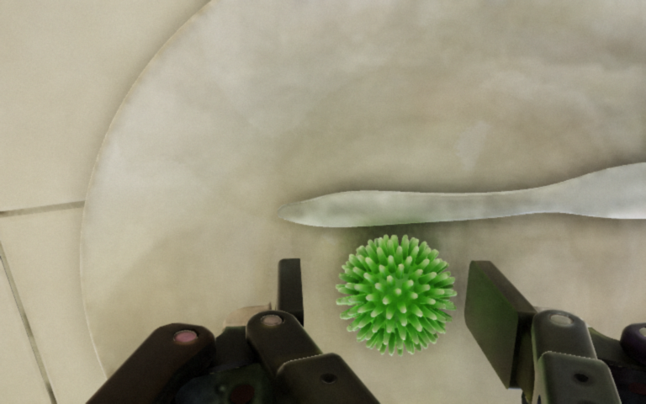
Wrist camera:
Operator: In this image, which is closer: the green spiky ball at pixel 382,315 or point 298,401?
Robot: point 298,401
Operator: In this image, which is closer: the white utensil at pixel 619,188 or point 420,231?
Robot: the white utensil at pixel 619,188
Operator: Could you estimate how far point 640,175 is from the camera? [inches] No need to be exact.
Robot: approximately 6 in
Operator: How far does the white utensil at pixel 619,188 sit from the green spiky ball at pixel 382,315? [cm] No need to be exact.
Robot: approximately 8 cm
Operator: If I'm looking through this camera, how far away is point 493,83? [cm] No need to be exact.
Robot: approximately 16 cm
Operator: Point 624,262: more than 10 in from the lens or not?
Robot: no
